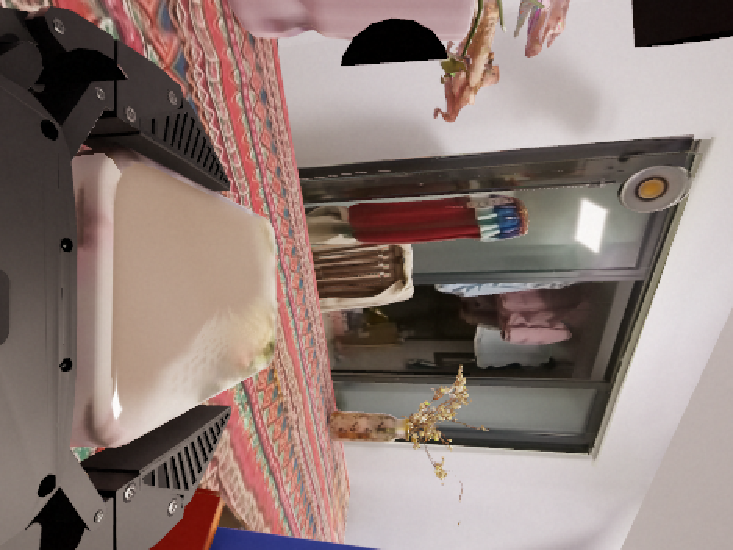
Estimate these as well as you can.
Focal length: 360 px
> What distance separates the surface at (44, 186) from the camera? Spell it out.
six centimetres
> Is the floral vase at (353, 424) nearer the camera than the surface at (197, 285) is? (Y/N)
N
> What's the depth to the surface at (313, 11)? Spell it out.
forty centimetres
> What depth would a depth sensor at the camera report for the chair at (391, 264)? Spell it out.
one hundred seventy-seven centimetres
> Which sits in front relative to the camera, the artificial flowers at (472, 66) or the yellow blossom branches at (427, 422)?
the artificial flowers
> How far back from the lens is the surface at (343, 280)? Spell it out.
one hundred eighty-one centimetres
